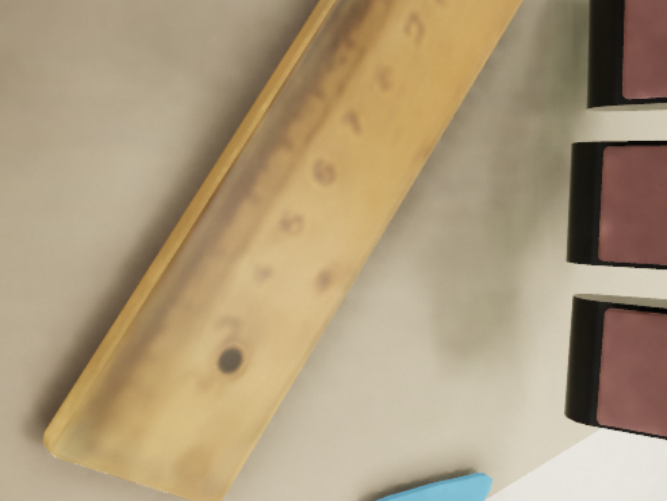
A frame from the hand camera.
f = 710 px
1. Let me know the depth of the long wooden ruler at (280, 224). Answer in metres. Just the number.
0.118
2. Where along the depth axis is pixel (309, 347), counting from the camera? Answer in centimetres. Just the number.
12.9
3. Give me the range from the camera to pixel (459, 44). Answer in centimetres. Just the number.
13.1
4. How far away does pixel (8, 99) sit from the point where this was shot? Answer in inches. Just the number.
3.7
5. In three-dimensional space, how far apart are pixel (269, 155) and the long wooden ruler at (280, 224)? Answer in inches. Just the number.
0.5
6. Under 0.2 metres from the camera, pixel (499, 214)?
yes
